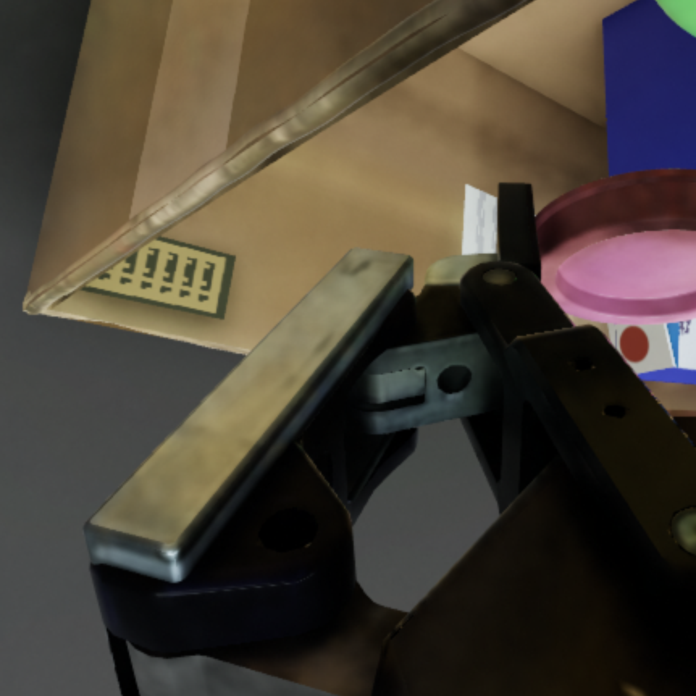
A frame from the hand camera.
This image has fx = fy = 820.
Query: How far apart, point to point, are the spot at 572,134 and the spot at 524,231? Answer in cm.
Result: 55.2 centimeters
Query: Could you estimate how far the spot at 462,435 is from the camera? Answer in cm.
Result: 58.2 centimeters
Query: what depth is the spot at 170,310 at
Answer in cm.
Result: 42.1 centimeters
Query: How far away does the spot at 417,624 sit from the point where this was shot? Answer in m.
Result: 0.076 meters
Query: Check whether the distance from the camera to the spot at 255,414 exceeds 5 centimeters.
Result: yes
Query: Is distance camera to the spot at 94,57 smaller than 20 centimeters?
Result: no
